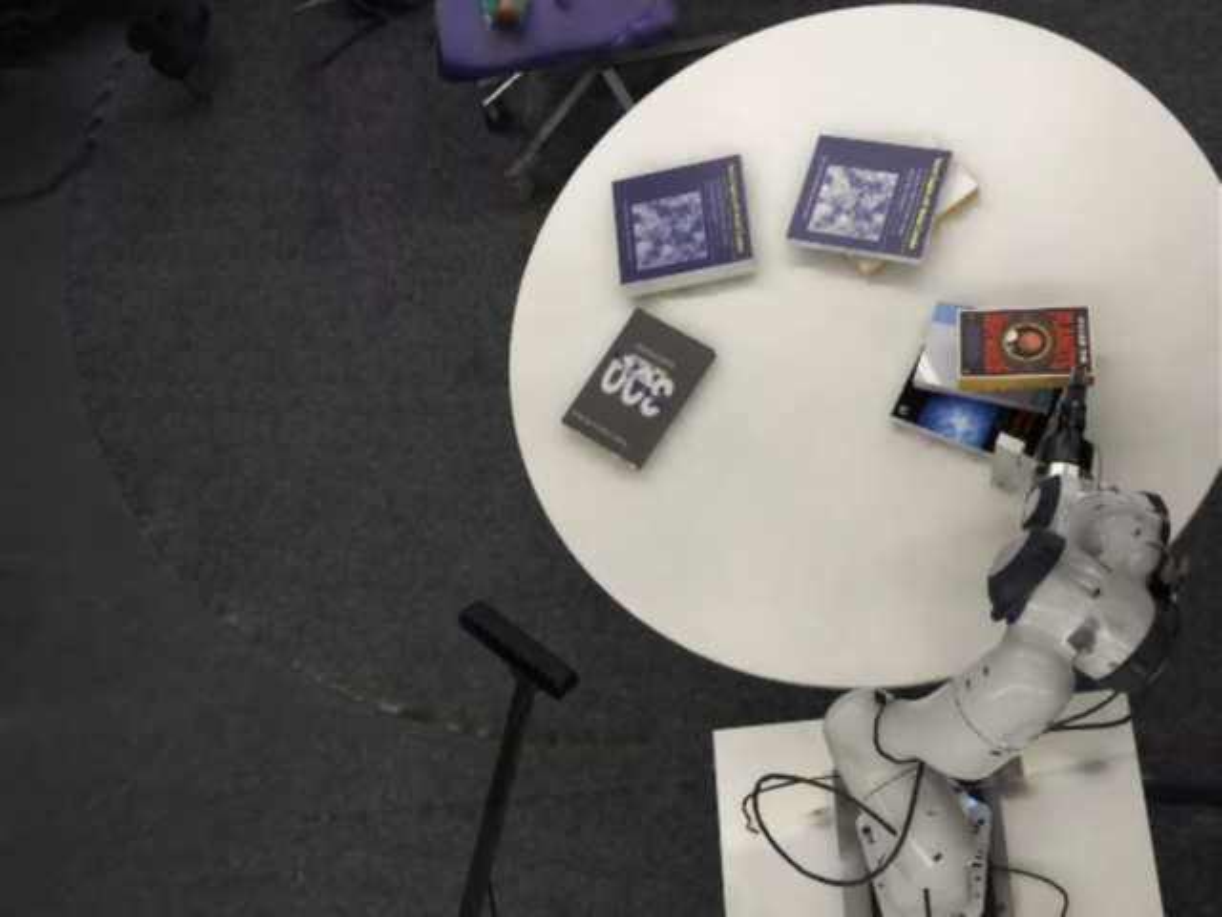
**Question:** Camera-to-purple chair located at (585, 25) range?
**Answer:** approx. 10.2 feet

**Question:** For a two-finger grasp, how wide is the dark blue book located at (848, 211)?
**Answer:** approx. 0.8 feet

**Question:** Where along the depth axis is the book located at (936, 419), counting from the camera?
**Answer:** approx. 8.1 feet

